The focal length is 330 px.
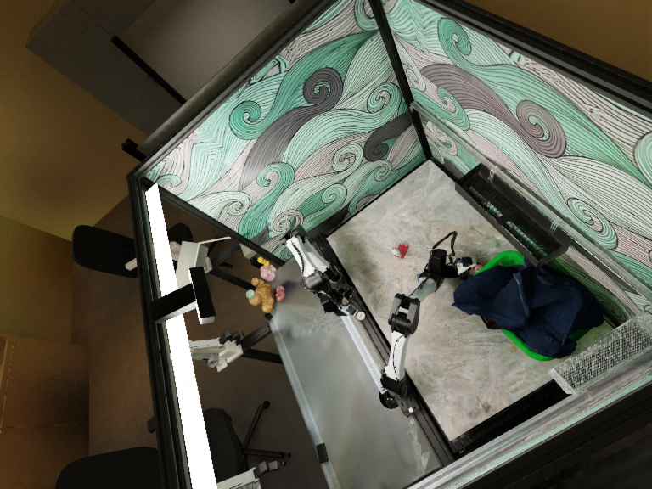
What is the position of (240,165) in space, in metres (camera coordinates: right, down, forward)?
(-0.352, -0.324, 1.372)

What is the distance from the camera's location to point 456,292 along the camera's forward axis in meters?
1.247

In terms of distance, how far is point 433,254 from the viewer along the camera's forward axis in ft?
4.478

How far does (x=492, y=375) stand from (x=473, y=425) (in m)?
0.196

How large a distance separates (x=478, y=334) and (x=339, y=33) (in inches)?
49.24

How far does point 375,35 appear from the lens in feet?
4.012

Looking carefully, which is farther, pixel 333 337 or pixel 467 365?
pixel 333 337

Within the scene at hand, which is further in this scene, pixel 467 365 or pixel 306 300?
pixel 306 300

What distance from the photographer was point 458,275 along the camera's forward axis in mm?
1389

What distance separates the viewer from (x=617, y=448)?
156.0cm

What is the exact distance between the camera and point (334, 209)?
1825 millimetres

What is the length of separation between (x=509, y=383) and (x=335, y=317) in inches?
30.47

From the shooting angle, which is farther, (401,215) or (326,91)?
(401,215)

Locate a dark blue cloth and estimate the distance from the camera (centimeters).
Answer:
(535, 306), 109.0 centimeters

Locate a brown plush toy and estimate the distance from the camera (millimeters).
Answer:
[262, 290], 1779 millimeters

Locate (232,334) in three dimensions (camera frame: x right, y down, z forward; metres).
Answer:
(-0.483, 0.465, 1.710)

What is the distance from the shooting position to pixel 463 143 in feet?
4.162

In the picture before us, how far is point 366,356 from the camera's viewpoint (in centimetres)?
150.6

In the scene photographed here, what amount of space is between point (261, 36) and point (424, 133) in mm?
874
